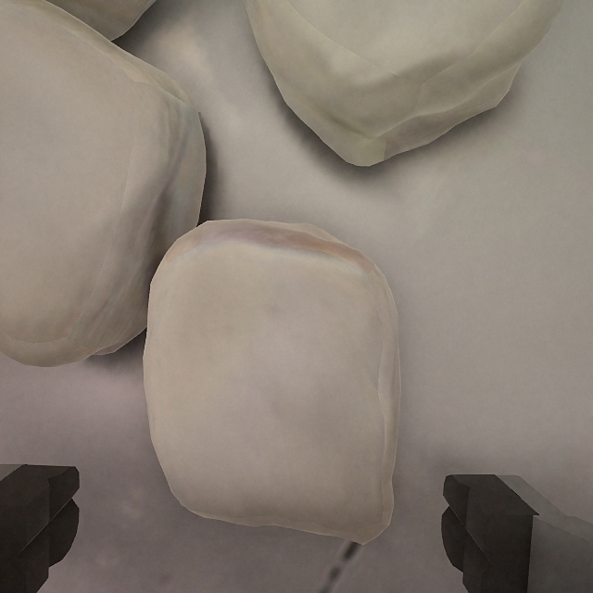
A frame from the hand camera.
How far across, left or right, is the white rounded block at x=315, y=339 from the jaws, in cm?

right: 1.2cm

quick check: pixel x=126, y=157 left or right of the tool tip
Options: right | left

left

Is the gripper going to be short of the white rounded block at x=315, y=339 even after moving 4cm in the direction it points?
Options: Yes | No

No

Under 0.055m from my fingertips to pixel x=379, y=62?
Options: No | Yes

No

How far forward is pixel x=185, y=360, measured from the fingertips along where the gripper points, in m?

0.014m

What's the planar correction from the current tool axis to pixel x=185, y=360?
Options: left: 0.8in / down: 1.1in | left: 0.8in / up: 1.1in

left: 0.8in / up: 1.1in

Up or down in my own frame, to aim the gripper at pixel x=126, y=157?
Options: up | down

up

